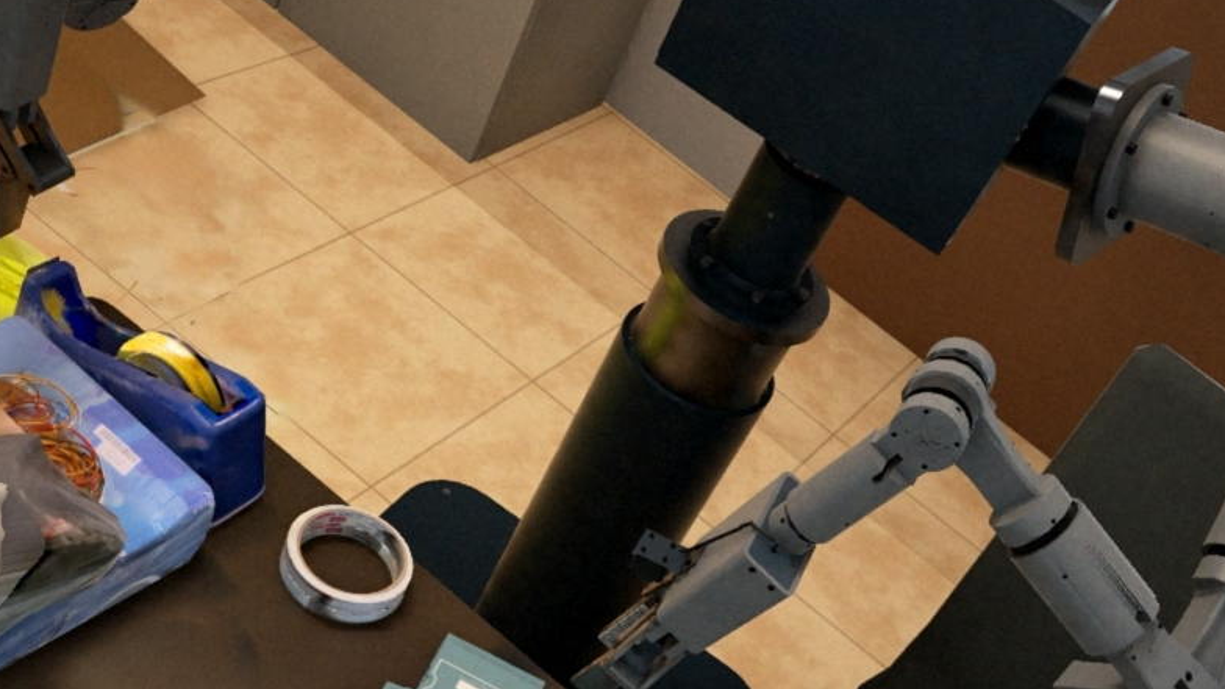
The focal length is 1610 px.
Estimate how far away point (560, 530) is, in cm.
157.1
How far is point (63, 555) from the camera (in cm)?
93.0
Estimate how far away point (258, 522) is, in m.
1.21
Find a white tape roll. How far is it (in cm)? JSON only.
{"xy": [292, 556], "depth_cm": 117.2}
